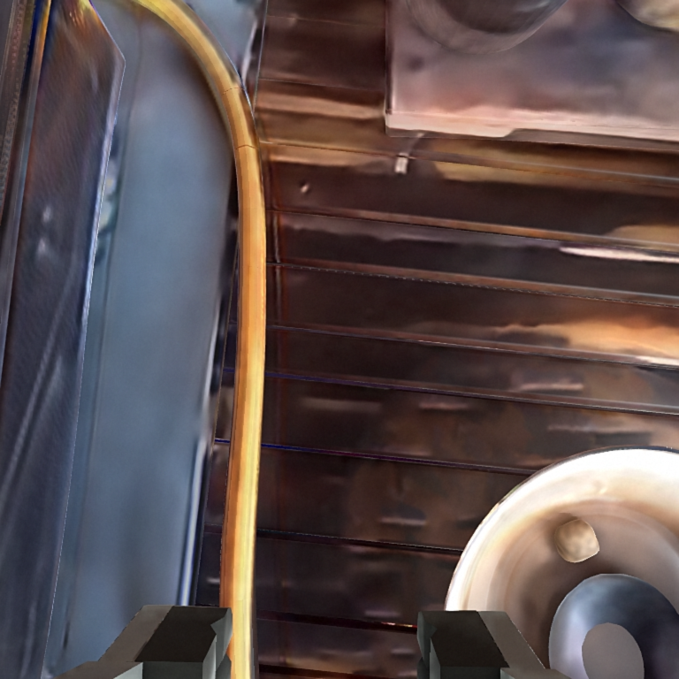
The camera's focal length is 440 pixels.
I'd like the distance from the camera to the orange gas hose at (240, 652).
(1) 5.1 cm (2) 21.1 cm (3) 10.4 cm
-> 2
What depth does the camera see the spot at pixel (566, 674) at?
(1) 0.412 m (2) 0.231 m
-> 2
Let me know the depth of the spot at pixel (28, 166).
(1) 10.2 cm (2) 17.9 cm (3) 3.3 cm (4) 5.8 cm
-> 2
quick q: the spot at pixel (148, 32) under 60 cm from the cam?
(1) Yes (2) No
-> 1
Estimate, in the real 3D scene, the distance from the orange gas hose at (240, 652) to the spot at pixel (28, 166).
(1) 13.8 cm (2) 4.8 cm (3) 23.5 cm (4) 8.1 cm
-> 3
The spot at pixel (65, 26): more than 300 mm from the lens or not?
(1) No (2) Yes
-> 1
